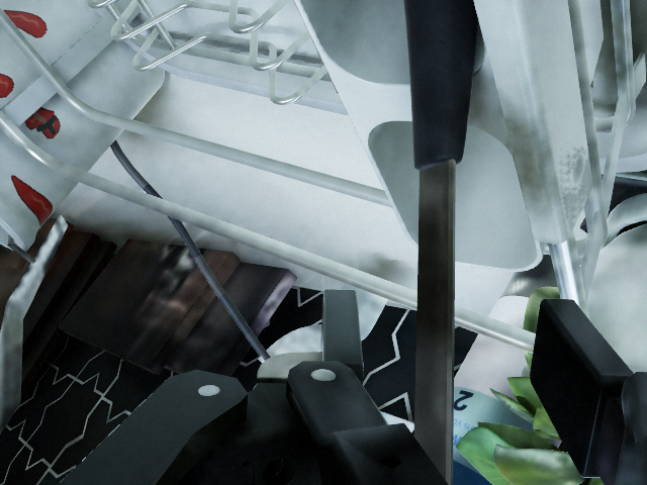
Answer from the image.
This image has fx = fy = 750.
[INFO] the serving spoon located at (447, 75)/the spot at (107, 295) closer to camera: The serving spoon located at (447, 75)
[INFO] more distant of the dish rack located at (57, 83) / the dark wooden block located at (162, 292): The dark wooden block
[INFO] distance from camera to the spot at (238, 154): 16.2 inches
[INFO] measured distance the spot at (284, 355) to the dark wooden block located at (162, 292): 32.2 inches
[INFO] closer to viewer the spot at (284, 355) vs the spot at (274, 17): The spot at (284, 355)
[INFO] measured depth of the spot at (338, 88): 7.9 inches
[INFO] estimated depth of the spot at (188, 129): 26.1 inches
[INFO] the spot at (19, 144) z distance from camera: 19.0 inches
